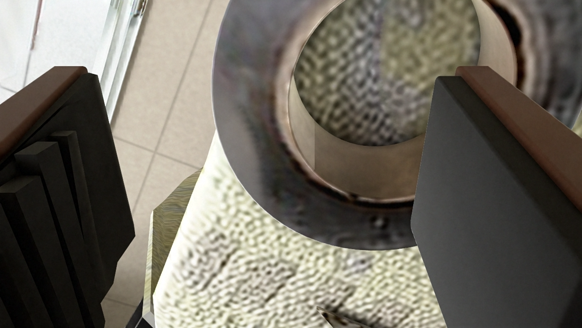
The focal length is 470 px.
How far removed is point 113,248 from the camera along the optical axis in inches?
2.57

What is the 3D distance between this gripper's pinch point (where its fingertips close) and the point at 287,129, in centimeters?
2.0

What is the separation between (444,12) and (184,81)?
0.909 metres

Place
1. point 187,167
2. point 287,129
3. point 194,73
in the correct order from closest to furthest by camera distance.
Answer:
point 287,129, point 194,73, point 187,167

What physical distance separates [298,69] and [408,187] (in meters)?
0.035

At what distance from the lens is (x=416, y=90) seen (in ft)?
0.351

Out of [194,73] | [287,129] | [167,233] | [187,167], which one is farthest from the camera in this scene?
[187,167]

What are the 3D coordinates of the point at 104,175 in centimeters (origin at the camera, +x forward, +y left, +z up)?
(6.2, 2.4, -0.2)

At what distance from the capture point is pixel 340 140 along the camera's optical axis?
0.111 metres

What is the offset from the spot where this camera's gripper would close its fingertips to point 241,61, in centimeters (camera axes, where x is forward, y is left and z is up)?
(1.2, 0.6, 1.6)

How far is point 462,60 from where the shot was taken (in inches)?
4.07

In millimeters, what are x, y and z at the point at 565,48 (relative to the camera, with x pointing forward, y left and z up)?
(80, -47, 20)

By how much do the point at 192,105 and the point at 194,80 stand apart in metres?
0.056

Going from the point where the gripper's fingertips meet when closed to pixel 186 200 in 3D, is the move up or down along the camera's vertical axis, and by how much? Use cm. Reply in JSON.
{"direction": "down", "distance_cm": 2.4}

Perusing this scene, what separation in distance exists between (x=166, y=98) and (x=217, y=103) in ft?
3.076

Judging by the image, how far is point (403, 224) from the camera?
0.326ft

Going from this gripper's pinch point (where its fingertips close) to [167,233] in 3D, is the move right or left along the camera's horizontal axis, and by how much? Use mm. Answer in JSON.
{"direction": "left", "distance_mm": 61}

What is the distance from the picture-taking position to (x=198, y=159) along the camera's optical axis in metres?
1.059

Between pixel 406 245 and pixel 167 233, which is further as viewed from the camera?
pixel 167 233

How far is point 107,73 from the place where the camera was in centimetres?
95.4

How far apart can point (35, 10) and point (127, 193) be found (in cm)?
42.7

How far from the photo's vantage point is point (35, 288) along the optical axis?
42 mm

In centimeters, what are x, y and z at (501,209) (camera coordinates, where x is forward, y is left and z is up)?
(4.3, -1.9, -0.4)

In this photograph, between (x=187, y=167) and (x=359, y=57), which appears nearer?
(x=359, y=57)

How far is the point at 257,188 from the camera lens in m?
0.094

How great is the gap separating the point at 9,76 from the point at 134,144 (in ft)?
0.931

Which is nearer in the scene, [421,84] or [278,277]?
[421,84]
